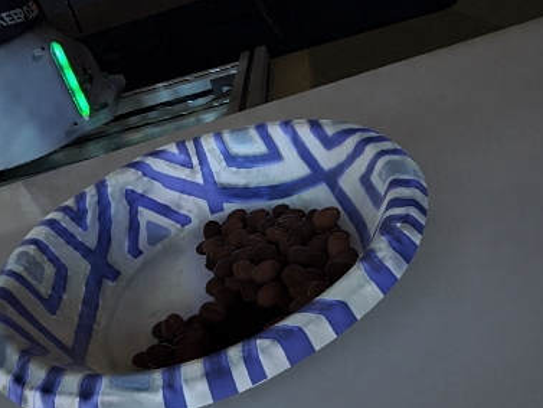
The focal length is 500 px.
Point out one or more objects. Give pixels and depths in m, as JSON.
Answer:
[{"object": "coffee beans", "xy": [215, 313], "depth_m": 0.173}, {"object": "patterned paper bowl", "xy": [32, 317], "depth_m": 0.160}]

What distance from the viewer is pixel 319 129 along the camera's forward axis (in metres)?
0.205

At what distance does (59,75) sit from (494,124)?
421mm

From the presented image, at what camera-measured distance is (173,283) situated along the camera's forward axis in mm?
203

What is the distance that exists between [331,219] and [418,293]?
0.045 m

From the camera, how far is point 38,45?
0.493 meters

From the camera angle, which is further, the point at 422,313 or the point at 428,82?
the point at 428,82

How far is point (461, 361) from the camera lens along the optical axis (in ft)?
0.452

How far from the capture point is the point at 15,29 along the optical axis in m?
0.474

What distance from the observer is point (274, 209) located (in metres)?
0.216

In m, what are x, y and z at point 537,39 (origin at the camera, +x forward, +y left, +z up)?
(0.326, -0.173, 0.106)

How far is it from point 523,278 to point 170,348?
0.116 metres

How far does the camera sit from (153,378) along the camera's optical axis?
11.2 cm

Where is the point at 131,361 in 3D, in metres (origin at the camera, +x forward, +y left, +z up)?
(0.170, 0.049, -0.055)

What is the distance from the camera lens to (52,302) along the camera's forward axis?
0.577ft

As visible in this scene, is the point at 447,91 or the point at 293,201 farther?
the point at 447,91

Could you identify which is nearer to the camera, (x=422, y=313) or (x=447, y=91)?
(x=422, y=313)

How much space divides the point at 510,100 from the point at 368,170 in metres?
0.134
